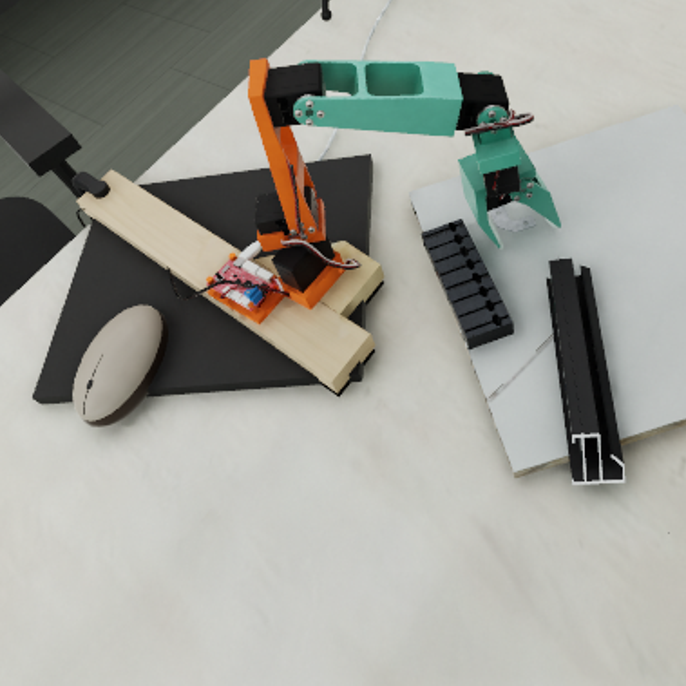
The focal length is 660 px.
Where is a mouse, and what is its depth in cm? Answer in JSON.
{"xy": [123, 357], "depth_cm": 55.0}
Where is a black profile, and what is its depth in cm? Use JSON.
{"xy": [576, 359], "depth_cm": 46.9}
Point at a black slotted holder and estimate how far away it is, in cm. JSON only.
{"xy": [475, 314], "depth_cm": 51.6}
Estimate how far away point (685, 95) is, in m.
0.64
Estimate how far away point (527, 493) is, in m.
0.47
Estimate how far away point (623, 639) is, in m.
0.41
